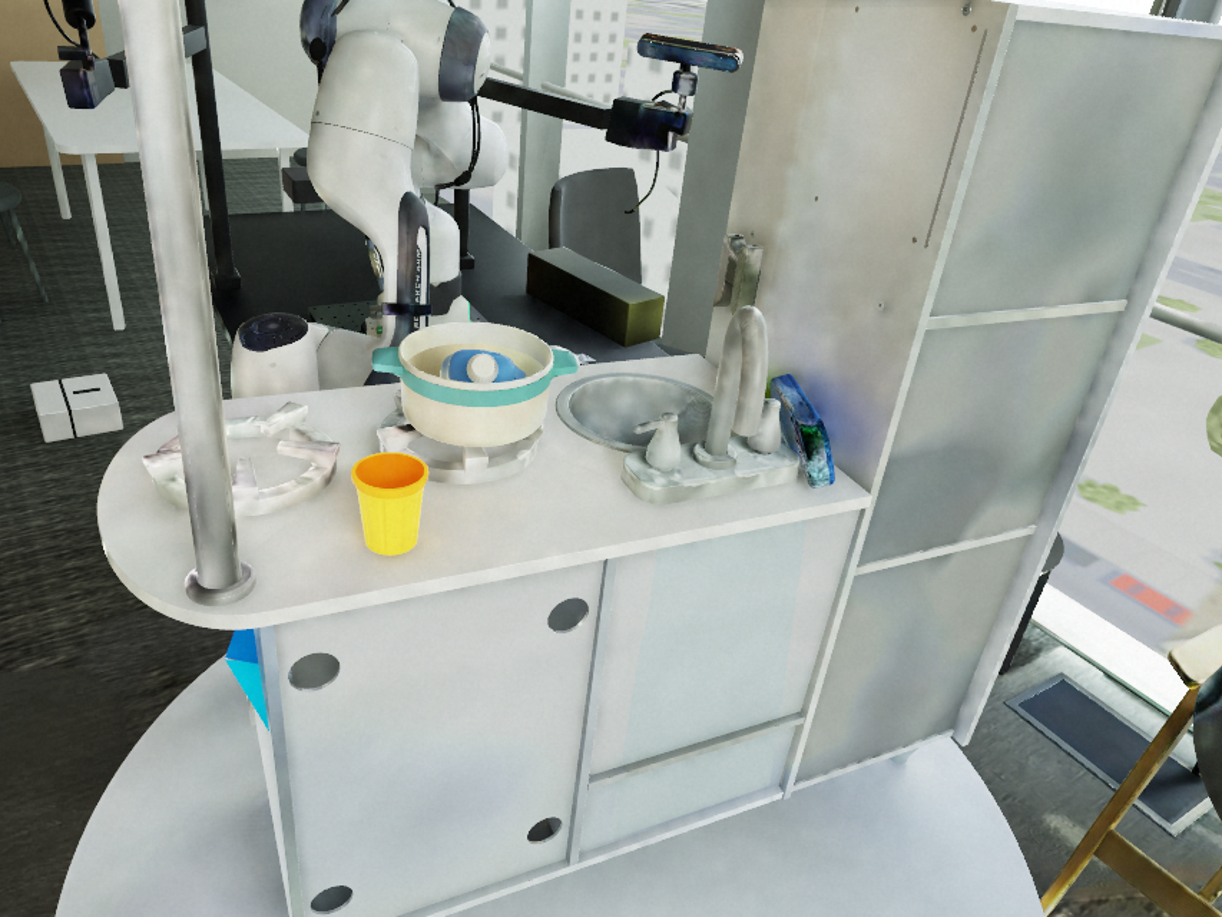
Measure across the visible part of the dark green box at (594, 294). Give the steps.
Actual size ≈ 13.2 cm
Endpoints: (580, 323), (608, 267)
Size in the image = √((608 − 580)² + (323 − 267)²) = 63 px
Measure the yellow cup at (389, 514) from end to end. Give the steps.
Actual size ≈ 7.2 cm
Endpoints: (389, 452), (389, 555)
Size in the image = 555 − 452 = 103 px
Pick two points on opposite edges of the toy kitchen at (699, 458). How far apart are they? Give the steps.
Actual size ≈ 85.6 cm
Endpoints: (113, 458), (1088, 458)
Size in the image = 1088 − 113 = 975 px
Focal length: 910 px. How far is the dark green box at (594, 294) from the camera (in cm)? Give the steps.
Depth = focal length × actual size ÷ size in the image = 910 × 13.2 ÷ 63 = 190.7 cm
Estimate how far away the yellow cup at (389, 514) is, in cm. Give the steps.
Depth = focal length × actual size ÷ size in the image = 910 × 7.2 ÷ 103 = 63.6 cm
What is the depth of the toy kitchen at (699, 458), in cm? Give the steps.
Depth = focal length × actual size ÷ size in the image = 910 × 85.6 ÷ 975 = 79.9 cm
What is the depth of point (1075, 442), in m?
0.874
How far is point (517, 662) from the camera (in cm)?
70.5
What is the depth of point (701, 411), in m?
0.907
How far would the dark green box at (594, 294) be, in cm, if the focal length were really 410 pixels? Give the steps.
Depth = focal length × actual size ÷ size in the image = 410 × 13.2 ÷ 63 = 85.9 cm
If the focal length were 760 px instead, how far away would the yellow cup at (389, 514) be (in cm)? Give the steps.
Depth = focal length × actual size ÷ size in the image = 760 × 7.2 ÷ 103 = 53.1 cm
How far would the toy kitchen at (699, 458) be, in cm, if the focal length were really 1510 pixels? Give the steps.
Depth = focal length × actual size ÷ size in the image = 1510 × 85.6 ÷ 975 = 132.6 cm
